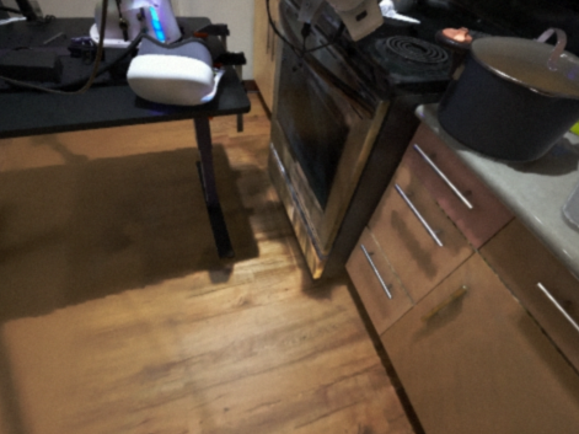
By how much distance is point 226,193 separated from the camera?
1585 mm

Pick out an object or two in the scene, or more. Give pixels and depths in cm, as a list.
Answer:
- virtual reality headset (194, 78): 61.9 cm
- black pot (480, 111): 51.1 cm
- drawer (405, 210): 81.3 cm

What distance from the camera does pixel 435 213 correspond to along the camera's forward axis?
2.323 feet

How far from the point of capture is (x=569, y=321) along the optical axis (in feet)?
1.469

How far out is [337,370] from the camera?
3.598 ft

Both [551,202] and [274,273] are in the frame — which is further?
[274,273]

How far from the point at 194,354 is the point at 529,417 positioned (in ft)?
3.148

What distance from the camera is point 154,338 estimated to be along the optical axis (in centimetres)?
109.1

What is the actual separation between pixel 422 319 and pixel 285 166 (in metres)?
0.870

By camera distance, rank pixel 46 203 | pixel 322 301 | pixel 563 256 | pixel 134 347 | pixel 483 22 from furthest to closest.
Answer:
pixel 46 203 > pixel 322 301 > pixel 134 347 > pixel 483 22 > pixel 563 256

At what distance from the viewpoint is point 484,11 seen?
0.959 meters

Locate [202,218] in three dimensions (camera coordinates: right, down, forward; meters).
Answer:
(-0.438, 0.006, 1.463)

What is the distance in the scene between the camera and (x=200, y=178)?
1.500 meters

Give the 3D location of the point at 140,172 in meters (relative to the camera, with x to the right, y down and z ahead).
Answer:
(-0.824, -0.245, 1.610)

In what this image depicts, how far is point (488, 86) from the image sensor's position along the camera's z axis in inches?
19.12

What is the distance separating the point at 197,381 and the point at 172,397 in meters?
0.087

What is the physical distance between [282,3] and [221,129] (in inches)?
38.86

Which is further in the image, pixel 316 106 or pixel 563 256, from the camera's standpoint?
pixel 316 106
